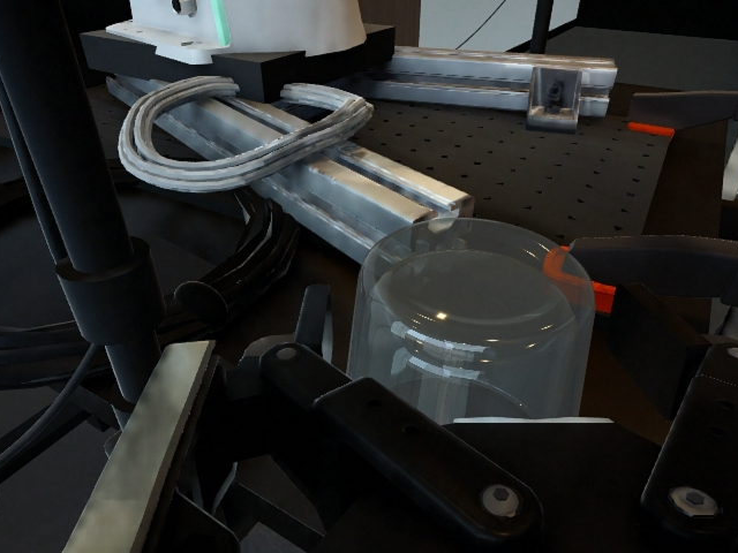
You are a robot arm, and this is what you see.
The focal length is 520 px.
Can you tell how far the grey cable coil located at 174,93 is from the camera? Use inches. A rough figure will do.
Depth: 13 inches.
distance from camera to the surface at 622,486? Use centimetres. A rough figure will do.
The surface at 622,486 sits about 8 centimetres away.
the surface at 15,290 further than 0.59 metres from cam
No
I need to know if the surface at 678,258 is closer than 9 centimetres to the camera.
No
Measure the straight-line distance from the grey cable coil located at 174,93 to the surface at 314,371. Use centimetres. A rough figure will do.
29 centimetres or so.
